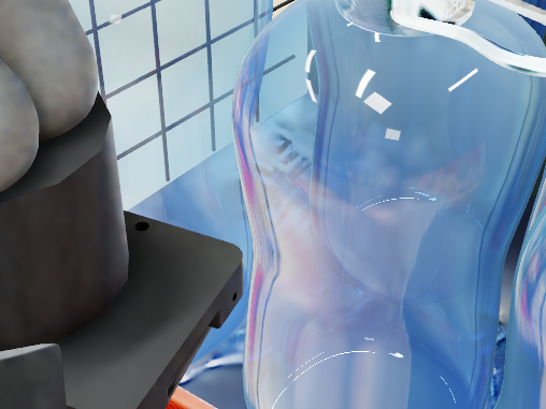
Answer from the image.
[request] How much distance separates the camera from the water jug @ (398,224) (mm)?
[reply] 385 mm
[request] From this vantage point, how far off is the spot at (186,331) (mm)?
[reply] 246 mm
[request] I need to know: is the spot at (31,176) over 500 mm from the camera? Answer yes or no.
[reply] no
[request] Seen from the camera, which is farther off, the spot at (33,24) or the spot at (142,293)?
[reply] the spot at (142,293)
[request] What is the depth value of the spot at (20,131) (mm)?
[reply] 214 mm
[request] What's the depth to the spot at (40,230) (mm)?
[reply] 223 mm
